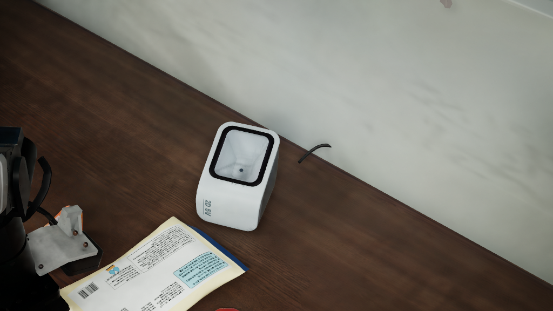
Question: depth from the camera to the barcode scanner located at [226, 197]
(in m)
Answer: 1.23 metres.

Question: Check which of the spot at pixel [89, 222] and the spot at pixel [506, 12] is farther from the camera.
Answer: The spot at pixel [89, 222].

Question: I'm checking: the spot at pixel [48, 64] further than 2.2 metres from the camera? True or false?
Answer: False.

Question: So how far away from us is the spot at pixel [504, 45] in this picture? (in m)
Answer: 1.07 metres.

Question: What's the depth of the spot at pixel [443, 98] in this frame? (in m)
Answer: 1.17 metres.

